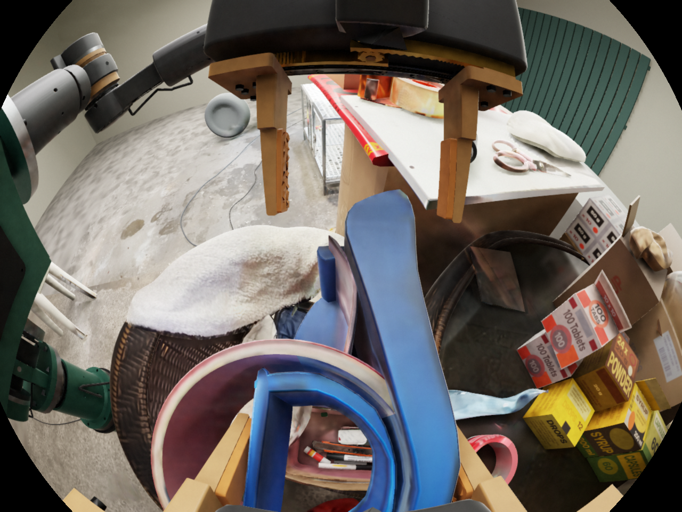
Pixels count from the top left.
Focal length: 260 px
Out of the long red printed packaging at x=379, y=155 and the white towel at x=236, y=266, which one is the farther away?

white towel

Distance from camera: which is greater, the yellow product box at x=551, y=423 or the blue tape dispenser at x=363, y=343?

yellow product box

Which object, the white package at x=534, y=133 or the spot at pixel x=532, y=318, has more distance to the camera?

spot at pixel x=532, y=318

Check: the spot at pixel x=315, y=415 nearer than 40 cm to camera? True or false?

False.

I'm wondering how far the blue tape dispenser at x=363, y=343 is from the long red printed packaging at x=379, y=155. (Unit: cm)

25.7

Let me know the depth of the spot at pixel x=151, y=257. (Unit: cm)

148.4

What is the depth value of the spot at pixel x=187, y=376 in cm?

6.7

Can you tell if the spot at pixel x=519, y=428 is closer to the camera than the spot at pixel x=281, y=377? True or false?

False.

